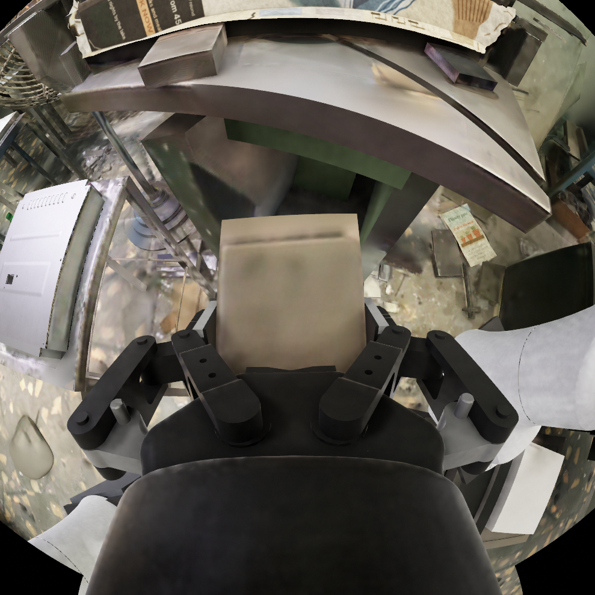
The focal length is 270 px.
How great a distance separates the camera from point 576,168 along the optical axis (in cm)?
73.3

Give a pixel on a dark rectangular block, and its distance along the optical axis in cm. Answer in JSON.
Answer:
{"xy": [468, 67], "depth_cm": 20.1}

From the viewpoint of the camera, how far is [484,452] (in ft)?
0.198

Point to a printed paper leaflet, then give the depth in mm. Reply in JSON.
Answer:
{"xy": [480, 246], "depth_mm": 1079}

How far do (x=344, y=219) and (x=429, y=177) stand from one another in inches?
5.15

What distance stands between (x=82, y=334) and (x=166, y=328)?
24.94 inches

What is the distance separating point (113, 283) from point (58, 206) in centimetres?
75.7

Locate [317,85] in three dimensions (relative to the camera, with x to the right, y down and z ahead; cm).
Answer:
(1.8, -18.3, 18.8)

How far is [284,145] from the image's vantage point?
0.388 m

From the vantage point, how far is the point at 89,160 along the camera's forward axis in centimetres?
117.8

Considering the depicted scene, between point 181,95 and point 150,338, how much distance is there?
0.247 meters

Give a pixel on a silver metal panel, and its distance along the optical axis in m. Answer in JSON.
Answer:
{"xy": [34, 293], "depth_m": 0.293}

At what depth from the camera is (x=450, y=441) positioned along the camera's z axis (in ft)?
0.207

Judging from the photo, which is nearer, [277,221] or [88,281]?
[277,221]

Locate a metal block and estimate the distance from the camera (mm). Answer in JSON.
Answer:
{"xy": [199, 54], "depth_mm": 164}

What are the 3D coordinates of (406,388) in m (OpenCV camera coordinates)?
(0.404, 0.334, 0.920)

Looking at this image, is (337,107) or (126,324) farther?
(126,324)

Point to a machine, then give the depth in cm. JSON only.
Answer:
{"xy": [262, 123], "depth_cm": 22.3}

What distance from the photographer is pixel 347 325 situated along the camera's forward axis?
13.4 centimetres

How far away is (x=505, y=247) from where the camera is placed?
1095mm

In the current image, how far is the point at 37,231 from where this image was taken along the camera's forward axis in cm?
32.1

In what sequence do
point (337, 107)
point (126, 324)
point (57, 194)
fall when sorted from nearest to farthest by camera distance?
point (337, 107) < point (57, 194) < point (126, 324)
